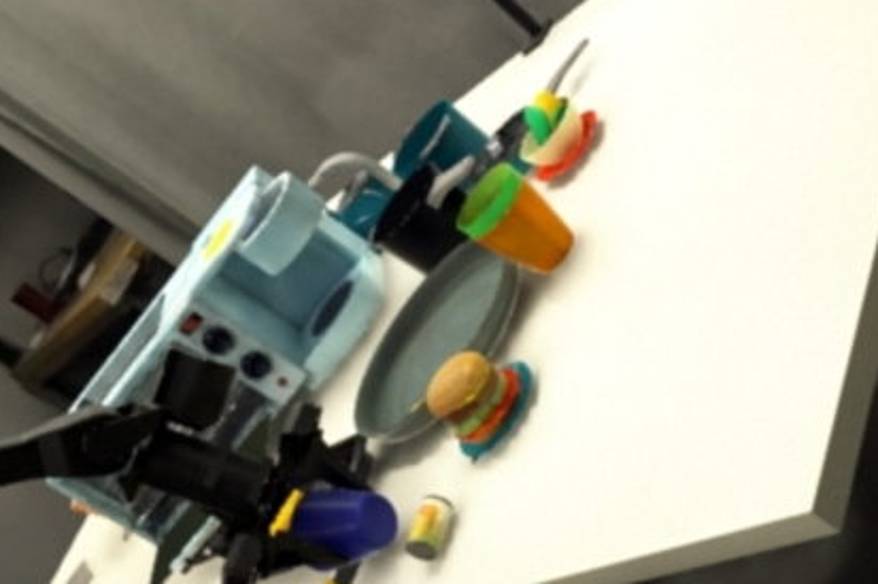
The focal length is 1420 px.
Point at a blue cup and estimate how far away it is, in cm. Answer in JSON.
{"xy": [375, 523], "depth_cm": 128.5}
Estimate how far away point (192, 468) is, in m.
1.28
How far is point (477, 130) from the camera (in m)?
1.75
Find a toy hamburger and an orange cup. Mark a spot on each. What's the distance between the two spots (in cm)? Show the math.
Toy hamburger: at (468, 408), depth: about 123.6 cm
Orange cup: at (534, 249), depth: about 135.4 cm
Difference in the image plane: about 16.1 cm
Depth difference = 135.4 - 123.6 = 11.8 cm
Straight-line distance = sqrt(difference in the image plane^2 + depth difference^2) = sqrt(16.1^2 + 11.8^2) = 20.0 cm
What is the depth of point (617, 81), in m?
1.54
